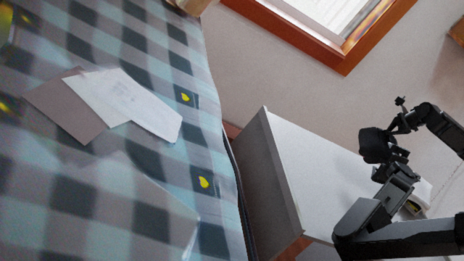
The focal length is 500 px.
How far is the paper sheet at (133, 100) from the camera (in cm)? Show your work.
Real size ≈ 29.7 cm
Edge pixels: (100, 79), (178, 130)
Size in the image = sqrt((178 - 100)^2 + (130 - 79)^2) = 93 px
Distance from the camera = focal length * real size / size in the image = 500 * 29.7 / 93 = 159.7 cm
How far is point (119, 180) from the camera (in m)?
1.302
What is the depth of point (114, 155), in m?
1.358
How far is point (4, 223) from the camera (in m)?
1.014
